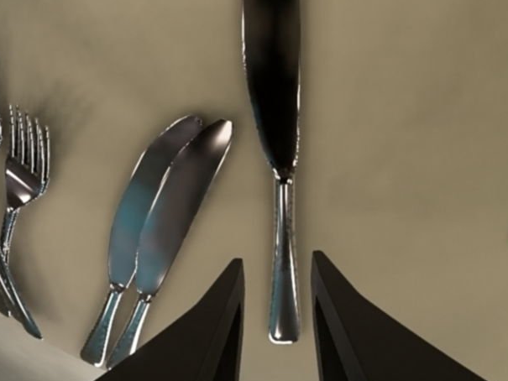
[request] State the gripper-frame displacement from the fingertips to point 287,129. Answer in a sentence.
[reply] Move 0.4 centimetres right, 3.8 centimetres up and 3.1 centimetres forward.
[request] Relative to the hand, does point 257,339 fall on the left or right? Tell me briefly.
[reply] Left, as far as I can tell.
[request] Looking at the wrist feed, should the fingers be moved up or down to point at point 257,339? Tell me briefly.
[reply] Should be down.
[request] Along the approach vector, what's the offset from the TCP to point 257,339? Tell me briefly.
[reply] Around 3.6 centimetres forward.
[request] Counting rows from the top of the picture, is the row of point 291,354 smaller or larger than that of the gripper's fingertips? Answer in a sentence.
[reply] The row number is larger for point 291,354.
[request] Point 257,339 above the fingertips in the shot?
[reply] No.
